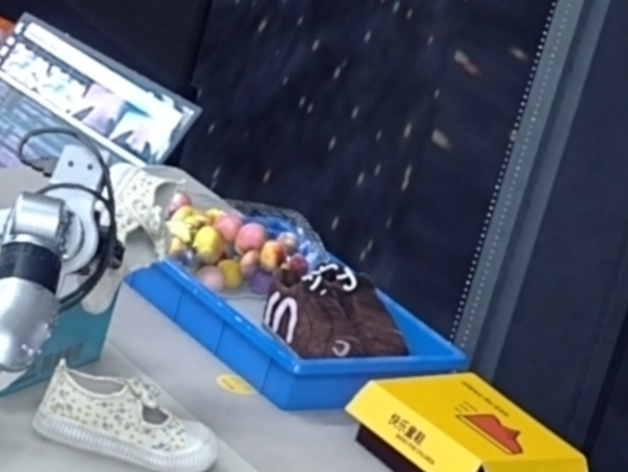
2 m: is the yellow box @ <470, 466> farther than that from the camera? True or false?
Answer: true
Find the distance between point <457, 370> and the camera. Measure in m.
Answer: 4.17
How far into the scene is the floral shoe @ <165, 441>, counting from the camera? Measure in m.
Answer: 3.38
Estimate the real-world distance between the yellow box @ <470, 466> and point <335, 397>. Measure in m.
Answer: 0.26
Compute the norm of the vector from point <457, 370> to the floral shoe @ <165, 441>. Measure in m.
Answer: 0.85
Along the viewing direction, how far away is point <82, 446>? Measure in m.
Answer: 3.38
